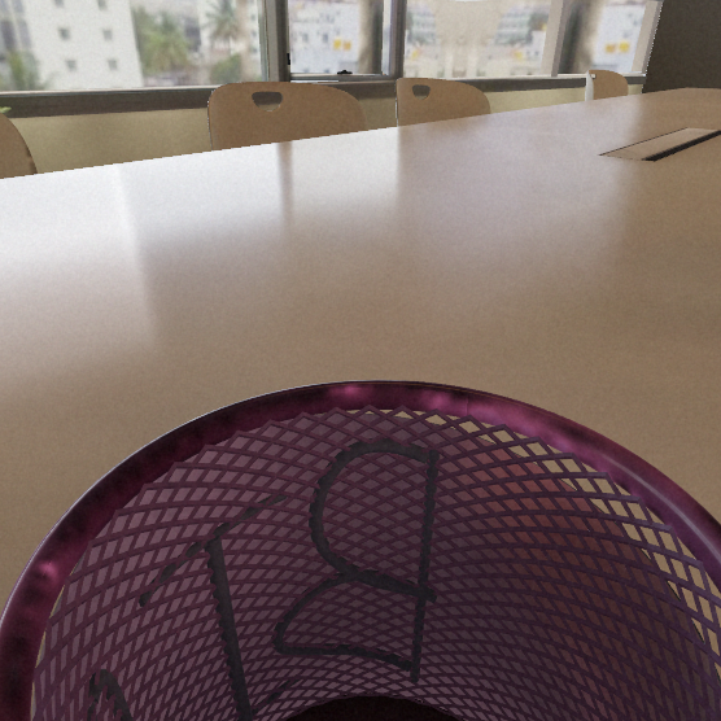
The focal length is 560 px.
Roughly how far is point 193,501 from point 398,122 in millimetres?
1479

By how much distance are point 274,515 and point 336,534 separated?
0.017 meters

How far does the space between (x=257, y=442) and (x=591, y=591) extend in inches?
2.56

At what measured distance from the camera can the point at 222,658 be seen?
0.116 m

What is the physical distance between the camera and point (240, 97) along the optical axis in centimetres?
113.1

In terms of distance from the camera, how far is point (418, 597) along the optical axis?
128 millimetres

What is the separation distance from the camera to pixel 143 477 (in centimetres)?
8.7

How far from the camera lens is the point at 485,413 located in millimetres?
103

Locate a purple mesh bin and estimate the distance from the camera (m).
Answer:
(218, 647), 0.116 m

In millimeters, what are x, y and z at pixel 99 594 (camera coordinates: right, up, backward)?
(-38, -34, -80)

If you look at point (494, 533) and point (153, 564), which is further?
point (494, 533)

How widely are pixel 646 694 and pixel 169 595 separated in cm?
8.0

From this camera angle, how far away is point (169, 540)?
0.315 ft

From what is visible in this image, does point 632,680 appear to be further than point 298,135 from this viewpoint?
No

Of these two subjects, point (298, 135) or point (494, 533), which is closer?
point (494, 533)

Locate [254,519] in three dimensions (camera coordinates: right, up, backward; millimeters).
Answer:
(-21, -32, -110)

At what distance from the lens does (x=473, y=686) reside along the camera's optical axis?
13.4 centimetres

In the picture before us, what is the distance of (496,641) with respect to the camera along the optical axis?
0.124 meters
